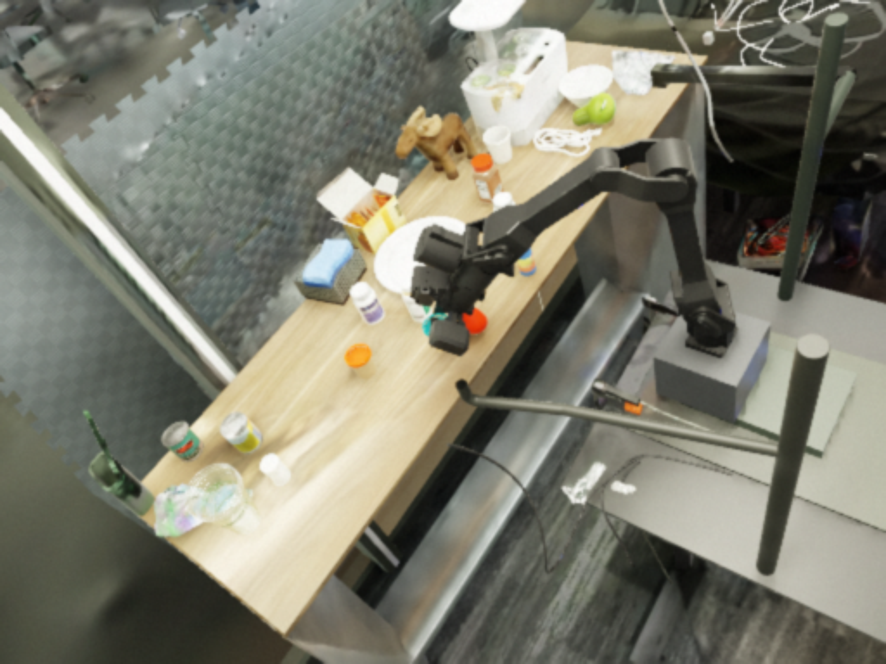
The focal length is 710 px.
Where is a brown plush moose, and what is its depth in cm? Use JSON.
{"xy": [450, 128], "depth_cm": 158.5}
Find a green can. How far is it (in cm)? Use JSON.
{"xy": [187, 448], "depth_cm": 130.8}
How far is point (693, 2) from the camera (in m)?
1.971
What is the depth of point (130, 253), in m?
1.190
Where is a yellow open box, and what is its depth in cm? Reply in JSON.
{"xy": [334, 197], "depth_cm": 153.8}
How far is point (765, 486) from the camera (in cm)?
116.8
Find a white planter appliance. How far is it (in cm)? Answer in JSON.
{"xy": [520, 59], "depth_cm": 160.0}
